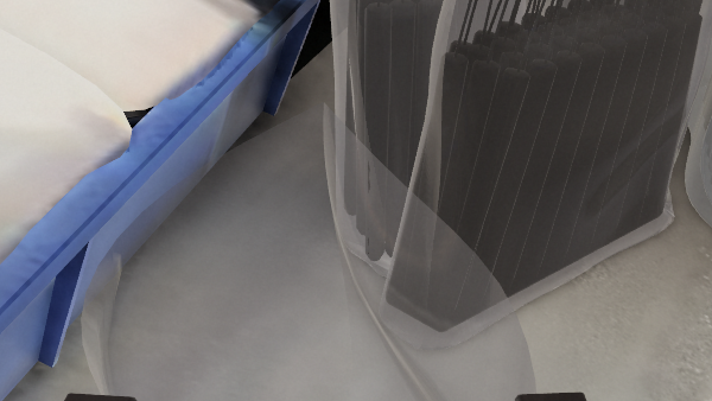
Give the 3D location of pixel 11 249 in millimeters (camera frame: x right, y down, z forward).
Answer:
(-95, 14, 388)

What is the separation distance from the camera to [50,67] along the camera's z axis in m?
0.44

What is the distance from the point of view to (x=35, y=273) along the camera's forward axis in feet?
1.26

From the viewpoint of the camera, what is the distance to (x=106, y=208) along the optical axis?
1.354 feet

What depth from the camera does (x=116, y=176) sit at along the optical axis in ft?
1.38

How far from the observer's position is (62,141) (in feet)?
1.37

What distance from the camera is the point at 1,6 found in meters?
0.47

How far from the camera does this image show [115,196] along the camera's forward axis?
16.38 inches

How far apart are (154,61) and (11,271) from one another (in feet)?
0.36

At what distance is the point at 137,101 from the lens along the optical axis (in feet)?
1.48

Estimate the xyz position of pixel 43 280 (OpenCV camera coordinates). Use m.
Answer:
(-0.087, 0.022, 0.390)

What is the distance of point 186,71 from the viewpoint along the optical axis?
0.47m

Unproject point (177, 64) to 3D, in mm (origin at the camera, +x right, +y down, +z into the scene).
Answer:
(-59, -45, 468)
